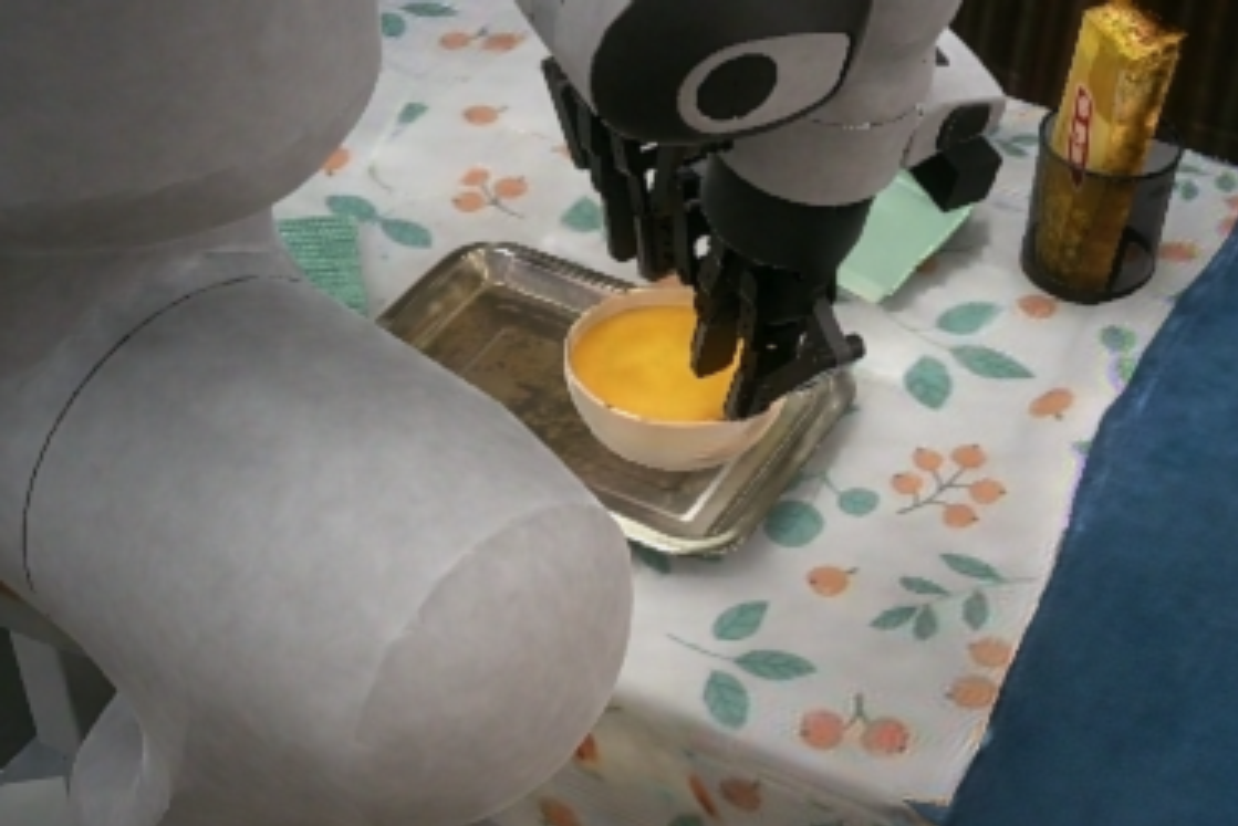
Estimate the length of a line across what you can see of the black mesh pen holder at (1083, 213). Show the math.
Actual span ≈ 7.6 cm
Edges: (1032, 196), (1164, 217)
Span in pixels = sqrt((1164 - 1032)^2 + (217 - 196)^2) = 134 px
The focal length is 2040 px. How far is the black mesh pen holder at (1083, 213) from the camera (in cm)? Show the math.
Depth = focal length * actual span / span in pixels = 2040 * 7.6 / 134 = 115.7 cm
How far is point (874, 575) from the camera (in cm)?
101.4
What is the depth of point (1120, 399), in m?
1.14
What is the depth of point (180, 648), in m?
0.47
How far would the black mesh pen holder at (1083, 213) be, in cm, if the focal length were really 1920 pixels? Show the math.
Depth = focal length * actual span / span in pixels = 1920 * 7.6 / 134 = 108.9 cm
